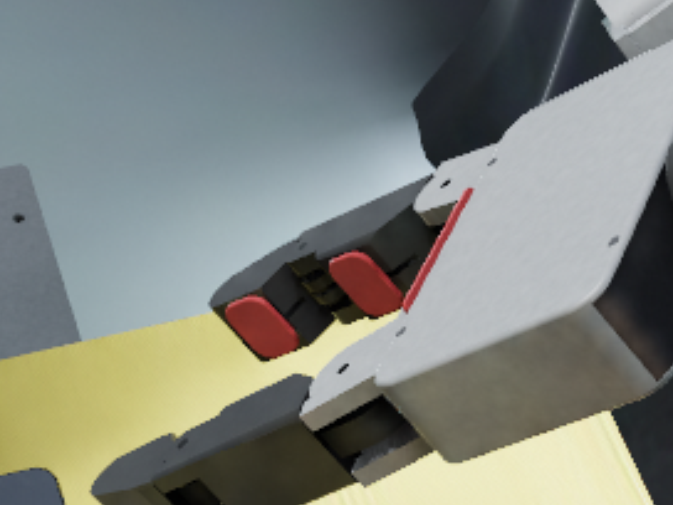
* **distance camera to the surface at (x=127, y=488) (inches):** 36.3
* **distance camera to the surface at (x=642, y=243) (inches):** 30.5
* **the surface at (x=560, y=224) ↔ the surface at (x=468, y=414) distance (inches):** 3.1
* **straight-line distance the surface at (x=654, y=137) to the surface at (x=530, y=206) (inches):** 2.3
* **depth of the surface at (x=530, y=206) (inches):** 33.4
